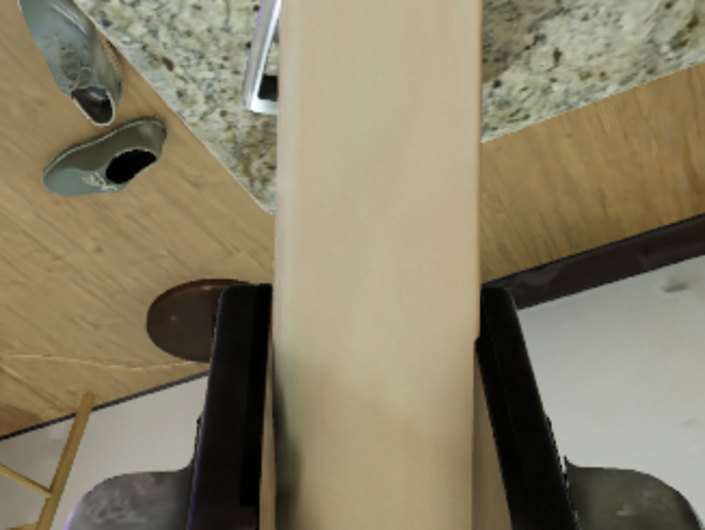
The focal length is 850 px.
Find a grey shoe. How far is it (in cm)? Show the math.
Pixel: (100, 152)
Edge pixels: (95, 134), (119, 189)
Size in the image = sqrt((119 - 95)**2 + (189 - 134)**2) = 60 px
Real size ~ 12.2 cm
Depth = focal length * real size / size in the image = 850 * 12.2 / 60 = 172.8 cm
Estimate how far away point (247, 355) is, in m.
0.095
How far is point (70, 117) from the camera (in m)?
1.672
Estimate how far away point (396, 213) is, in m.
0.096
